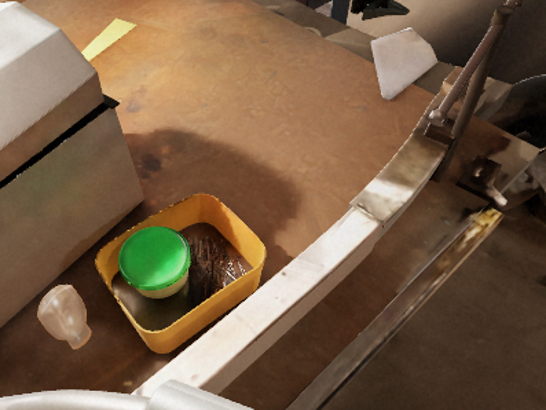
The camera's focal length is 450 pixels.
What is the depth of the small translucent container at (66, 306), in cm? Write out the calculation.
Physical size ≈ 8.2 cm
Edges: (48, 292), (85, 343)
Size in the image = √((85 − 48)² + (343 − 292)²) = 63 px
Distance = focal length × physical size / size in the image = 450 × 8.2 / 63 = 58.6 cm
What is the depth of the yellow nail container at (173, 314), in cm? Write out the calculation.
Physical size ≈ 20.2 cm
Edges: (122, 309), (244, 223)
Size in the image = √((244 − 122)² + (309 − 223)²) = 149 px
Distance = focal length × physical size / size in the image = 450 × 20.2 / 149 = 61.0 cm
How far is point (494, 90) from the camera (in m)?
0.85
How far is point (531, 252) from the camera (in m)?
1.45
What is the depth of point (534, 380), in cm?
121.5
